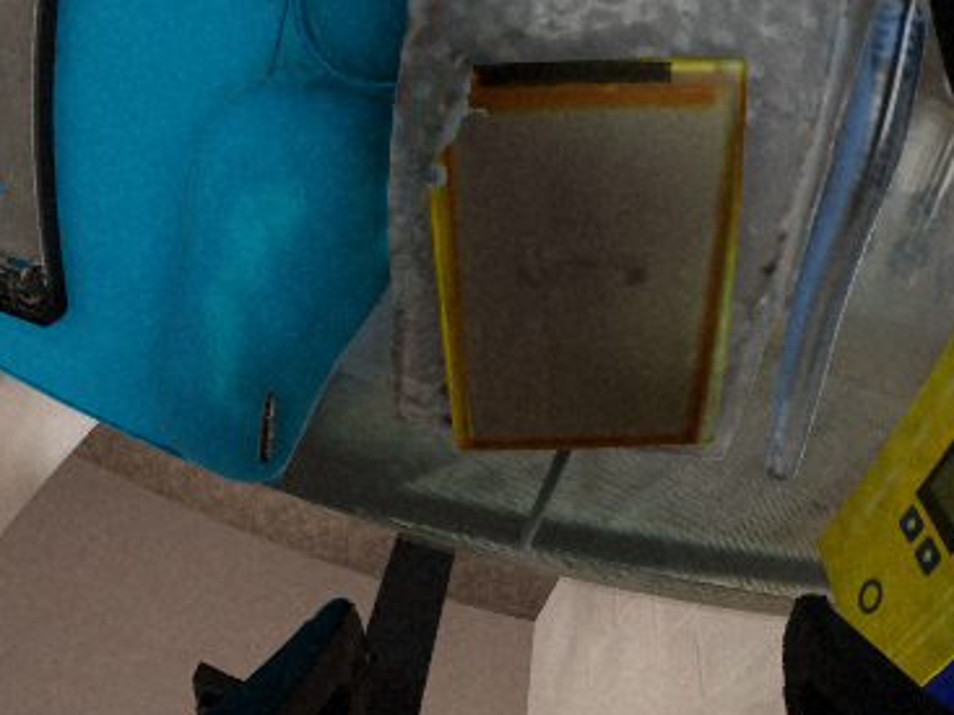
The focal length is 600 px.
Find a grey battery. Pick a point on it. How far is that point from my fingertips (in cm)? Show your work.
Where the fingertips would meet: at (576, 632), depth: about 9.1 cm
Grey battery: at (596, 172), depth: about 11.5 cm
Forward = object depth - fingertip depth = 11.5 - 9.1 = 2.4 cm
Right of the fingertips: about 0.5 cm
Down from the fingertips: about -8.1 cm
Straight-line distance = sqrt(forward^2 + right^2 + down^2) = sqrt(2.4^2 + 0.5^2 + (-8.1)^2) = 8.5 cm
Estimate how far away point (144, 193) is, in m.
0.128
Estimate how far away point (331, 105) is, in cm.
11.1
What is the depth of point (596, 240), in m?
0.121
